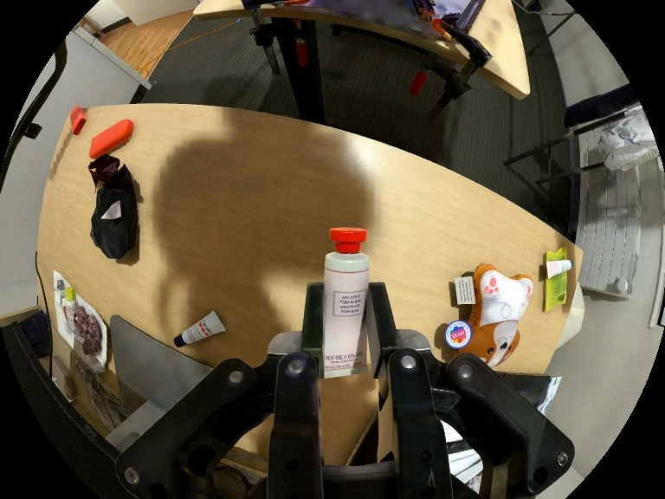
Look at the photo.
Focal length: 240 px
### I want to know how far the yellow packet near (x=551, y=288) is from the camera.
Looks like 247 mm.

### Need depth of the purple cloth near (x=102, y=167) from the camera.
I'd say 193 mm.

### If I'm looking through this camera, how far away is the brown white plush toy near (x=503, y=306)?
Around 200 mm.

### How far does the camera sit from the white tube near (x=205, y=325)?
Close to 252 mm.

